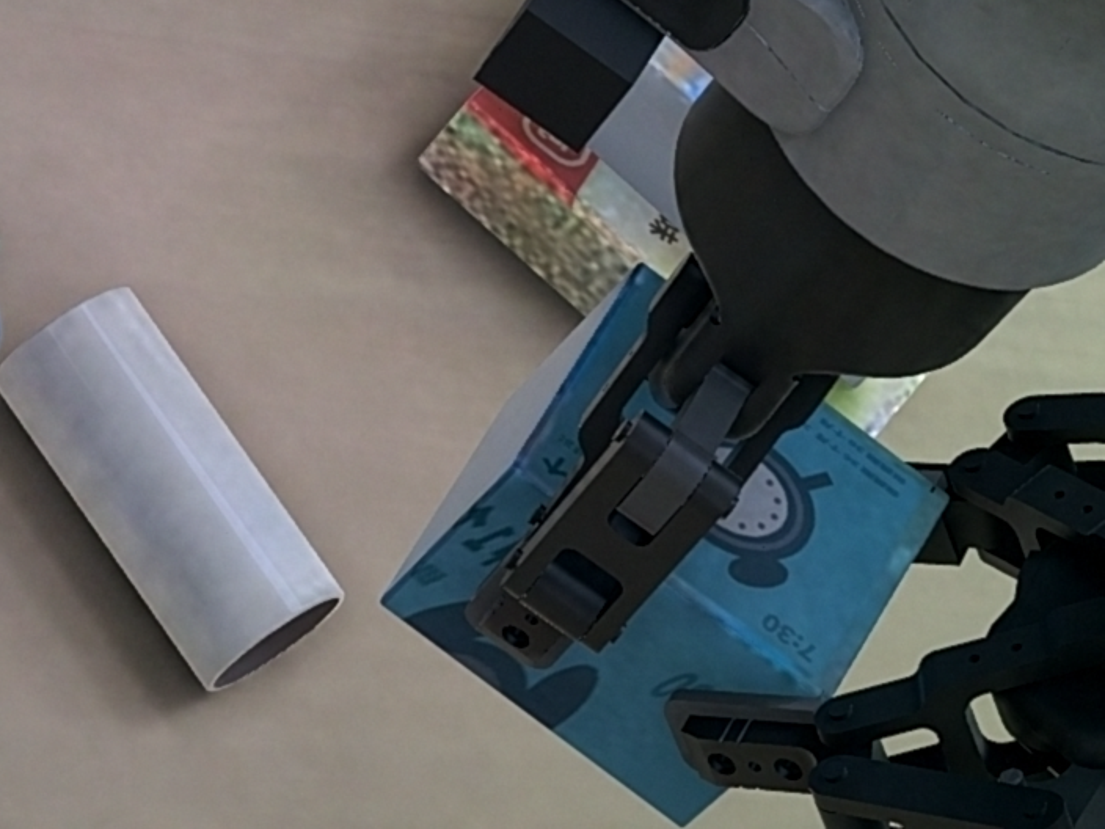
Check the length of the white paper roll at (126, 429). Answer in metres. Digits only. 0.11
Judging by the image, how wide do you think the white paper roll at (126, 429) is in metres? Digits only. 0.04
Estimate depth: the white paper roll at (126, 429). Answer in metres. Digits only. 1.38
